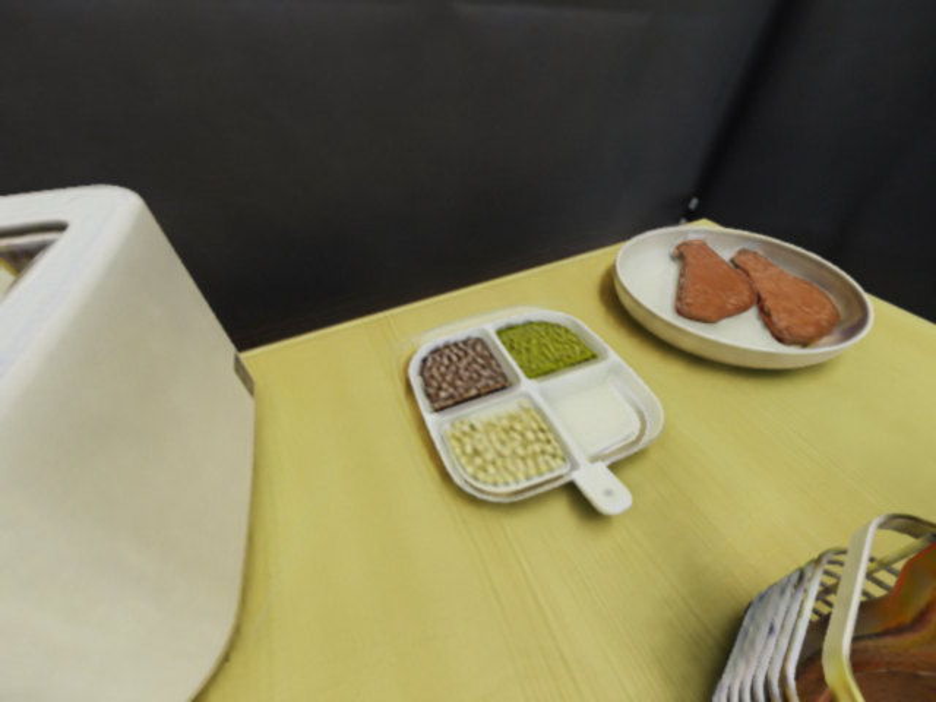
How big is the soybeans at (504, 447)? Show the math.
Physical size ≈ 6.6 cm
Edges: (456, 466), (549, 431)
Size in pixels = √((549 − 456)² + (466 − 431)²) = 99 px
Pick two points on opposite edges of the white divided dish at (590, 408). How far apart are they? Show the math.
Physical size ≈ 17.6 cm
Edges: (415, 393), (663, 423)
Size in pixels = √((663 − 415)² + (423 − 393)²) = 250 px
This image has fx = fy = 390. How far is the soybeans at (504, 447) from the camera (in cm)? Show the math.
Depth = focal length × physical size ÷ size in pixels = 390 × 6.6 ÷ 99 = 26.0 cm
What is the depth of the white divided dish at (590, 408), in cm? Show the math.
Depth = focal length × physical size ÷ size in pixels = 390 × 17.6 ÷ 250 = 27.5 cm
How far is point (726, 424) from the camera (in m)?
0.28
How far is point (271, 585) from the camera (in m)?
0.21
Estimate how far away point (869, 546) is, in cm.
12.1
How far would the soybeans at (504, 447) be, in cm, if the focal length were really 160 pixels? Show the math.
Depth = focal length × physical size ÷ size in pixels = 160 × 6.6 ÷ 99 = 10.7 cm
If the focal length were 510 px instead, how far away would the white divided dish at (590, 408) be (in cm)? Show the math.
Depth = focal length × physical size ÷ size in pixels = 510 × 17.6 ÷ 250 = 35.9 cm
